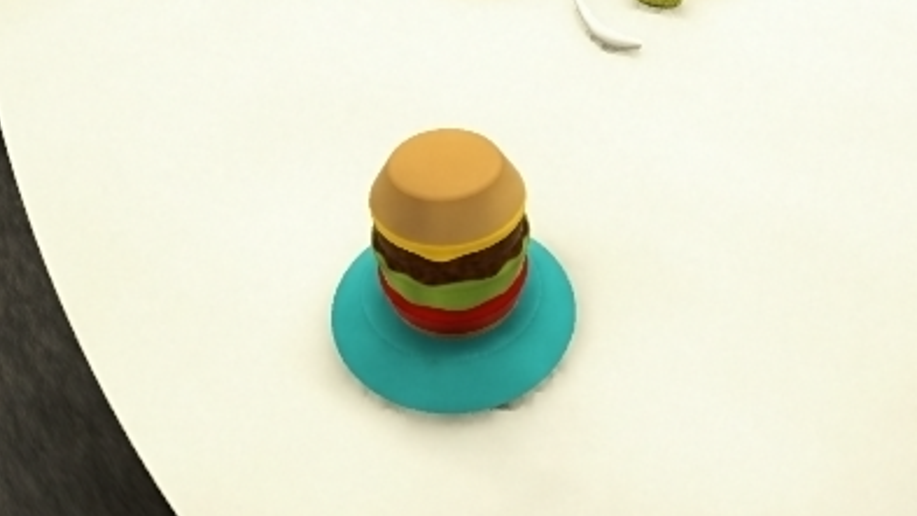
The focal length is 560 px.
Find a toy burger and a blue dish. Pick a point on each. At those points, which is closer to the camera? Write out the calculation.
Toy burger: pixel (465, 215), depth ≈ 15.7 cm
Blue dish: pixel (379, 365), depth ≈ 19.2 cm
Compare the depths: 15.7 < 19.2
Answer: toy burger
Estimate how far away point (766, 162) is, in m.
0.285
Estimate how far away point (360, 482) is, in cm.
17.0
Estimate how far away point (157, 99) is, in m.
0.347
